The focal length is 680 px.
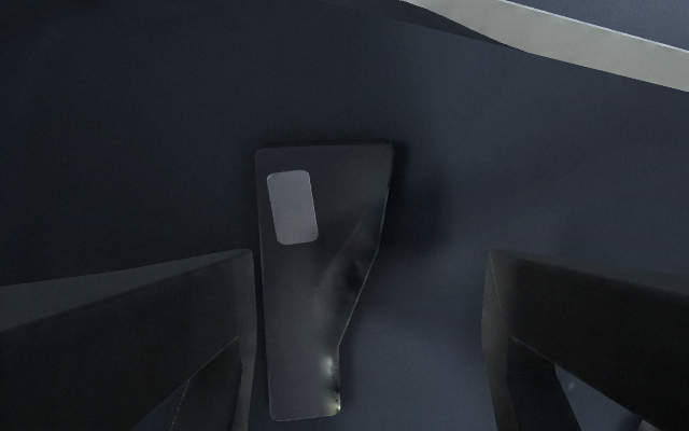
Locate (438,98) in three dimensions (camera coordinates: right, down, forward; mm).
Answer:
(14, -17, 101)

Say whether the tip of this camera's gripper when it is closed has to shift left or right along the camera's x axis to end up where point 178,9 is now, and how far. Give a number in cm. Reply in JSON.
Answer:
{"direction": "left", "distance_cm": 2.7}

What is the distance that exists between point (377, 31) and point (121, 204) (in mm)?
47

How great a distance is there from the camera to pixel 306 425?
0.12m

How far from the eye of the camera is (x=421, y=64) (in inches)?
3.90

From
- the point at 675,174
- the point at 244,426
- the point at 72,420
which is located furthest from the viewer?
the point at 675,174

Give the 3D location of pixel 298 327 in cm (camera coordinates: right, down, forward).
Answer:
(-0.8, 1.8, 11.2)

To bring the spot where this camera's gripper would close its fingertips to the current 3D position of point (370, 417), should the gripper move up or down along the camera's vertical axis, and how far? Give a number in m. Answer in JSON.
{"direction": "down", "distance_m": 0.026}

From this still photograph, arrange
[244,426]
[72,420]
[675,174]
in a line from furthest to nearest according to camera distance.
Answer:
1. [675,174]
2. [244,426]
3. [72,420]

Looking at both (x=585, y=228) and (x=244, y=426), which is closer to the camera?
(x=244, y=426)

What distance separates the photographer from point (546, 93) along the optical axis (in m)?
0.10

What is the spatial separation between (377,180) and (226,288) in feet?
0.12

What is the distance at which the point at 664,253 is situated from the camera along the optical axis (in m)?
0.11

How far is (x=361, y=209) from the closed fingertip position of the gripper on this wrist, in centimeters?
1.4

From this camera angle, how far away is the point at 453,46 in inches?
3.88

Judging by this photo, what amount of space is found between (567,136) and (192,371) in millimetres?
69

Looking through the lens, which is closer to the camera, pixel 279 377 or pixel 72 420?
pixel 72 420

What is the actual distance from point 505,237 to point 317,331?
0.03 metres

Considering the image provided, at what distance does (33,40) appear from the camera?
9.5 cm

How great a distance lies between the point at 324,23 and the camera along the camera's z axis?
9.6 cm

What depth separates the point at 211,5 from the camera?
95 millimetres

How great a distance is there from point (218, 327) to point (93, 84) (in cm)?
4.8

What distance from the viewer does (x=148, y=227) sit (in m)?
0.11

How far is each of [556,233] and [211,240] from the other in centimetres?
5.6

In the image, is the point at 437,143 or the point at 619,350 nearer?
the point at 619,350

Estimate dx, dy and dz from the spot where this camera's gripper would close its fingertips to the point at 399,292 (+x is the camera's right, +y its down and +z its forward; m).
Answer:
(0.006, 0.002, 0.017)

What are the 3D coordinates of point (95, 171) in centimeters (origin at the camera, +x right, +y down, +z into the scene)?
(-3.8, -0.7, 10.4)
